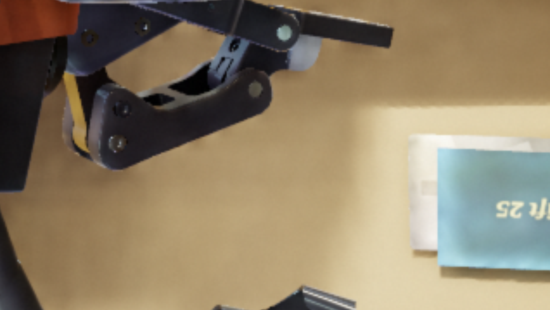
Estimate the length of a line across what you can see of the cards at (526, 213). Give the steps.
Physical size ≈ 5.2 cm
Edge pixels: (524, 268), (529, 152)
Apparent size = √((529 - 524)² + (268 - 152)²) = 116 px
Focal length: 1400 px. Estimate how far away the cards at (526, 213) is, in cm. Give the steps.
Depth = focal length × physical size / apparent size = 1400 × 5.2 / 116 = 62.8 cm
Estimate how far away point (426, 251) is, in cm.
61.3
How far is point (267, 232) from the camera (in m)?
0.614
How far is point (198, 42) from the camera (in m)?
0.646
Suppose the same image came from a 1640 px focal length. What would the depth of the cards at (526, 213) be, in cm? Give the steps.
Depth = focal length × physical size / apparent size = 1640 × 5.2 / 116 = 73.5 cm
